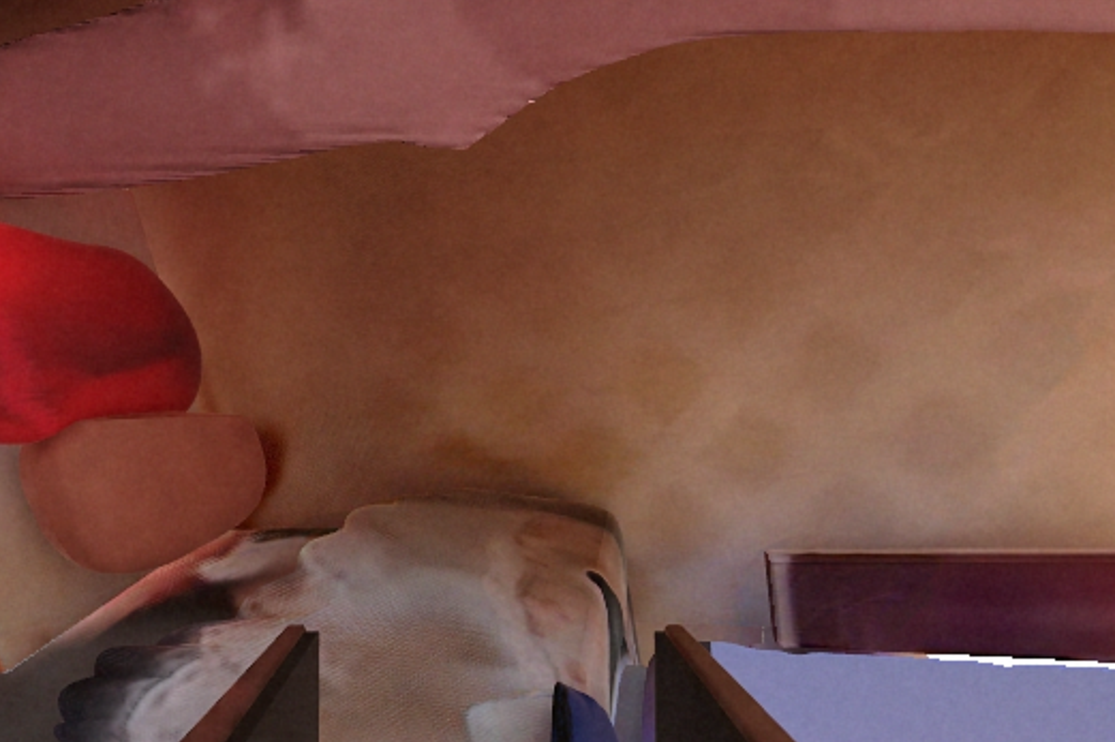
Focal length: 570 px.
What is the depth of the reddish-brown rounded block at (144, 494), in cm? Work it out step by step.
Physical size ≈ 10.5 cm
Edge pixels: (136, 413), (153, 568)
Size in pixels = sqrt((153 - 136)^2 + (568 - 413)^2) = 156 px
Distance = focal length * physical size / size in pixels = 570 * 10.5 / 156 = 38.4 cm
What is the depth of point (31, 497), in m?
0.344
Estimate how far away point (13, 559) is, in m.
0.354
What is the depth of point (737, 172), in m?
0.352
